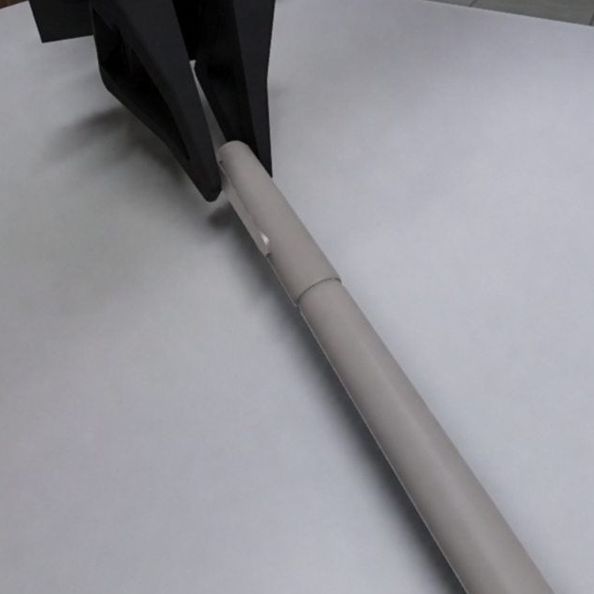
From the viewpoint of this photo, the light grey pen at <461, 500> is 4 in away.
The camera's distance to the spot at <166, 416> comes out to 5 in.
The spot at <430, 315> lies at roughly 6 in from the camera.
